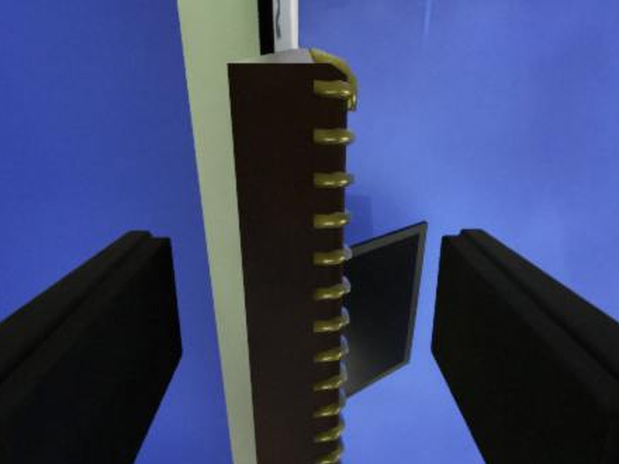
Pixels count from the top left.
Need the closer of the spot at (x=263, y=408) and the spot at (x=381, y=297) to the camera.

The spot at (x=263, y=408), by the look of it.

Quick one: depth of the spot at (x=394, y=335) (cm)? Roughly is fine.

The spot at (x=394, y=335) sits about 85 cm away.

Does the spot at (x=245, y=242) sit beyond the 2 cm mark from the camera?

yes

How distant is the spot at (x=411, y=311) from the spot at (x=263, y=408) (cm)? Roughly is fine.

Just about 82 cm.

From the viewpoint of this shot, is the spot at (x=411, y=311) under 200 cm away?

yes

